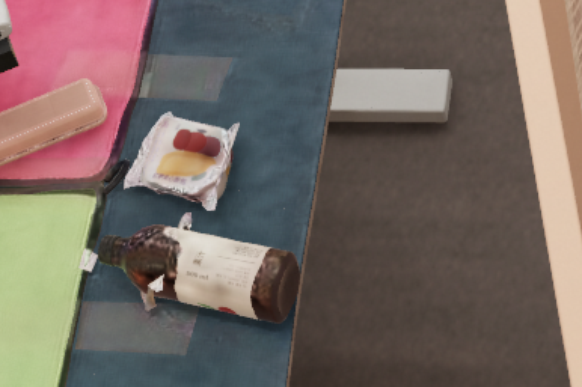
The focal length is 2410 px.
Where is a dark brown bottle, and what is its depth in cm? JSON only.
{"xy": [270, 276], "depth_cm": 215.6}
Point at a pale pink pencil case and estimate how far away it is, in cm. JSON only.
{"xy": [18, 125], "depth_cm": 234.9}
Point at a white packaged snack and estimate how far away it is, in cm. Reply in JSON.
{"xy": [169, 152], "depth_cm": 230.1}
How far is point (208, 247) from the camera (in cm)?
218.8
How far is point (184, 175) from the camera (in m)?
2.269
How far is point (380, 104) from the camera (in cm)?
322.8
